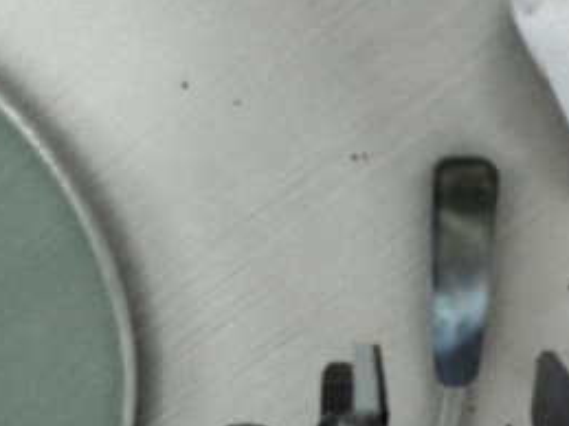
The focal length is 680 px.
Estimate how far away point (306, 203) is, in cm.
21.7
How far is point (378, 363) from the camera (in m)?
0.15
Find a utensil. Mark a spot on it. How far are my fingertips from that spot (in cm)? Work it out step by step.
Where the fingertips would meet: pixel (454, 374), depth ≈ 16.9 cm
Utensil: pixel (458, 321), depth ≈ 21.2 cm
Ahead = object depth − fingertip depth = 21.2 − 16.9 = 4.3 cm
Right of the fingertips ≈ 1.0 cm
Down from the fingertips ≈ -0.9 cm
Distance = √(ahead² + right² + down²) = √(4.3² + 1.0² + (-0.9)²) = 4.5 cm
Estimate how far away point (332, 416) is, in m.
0.12
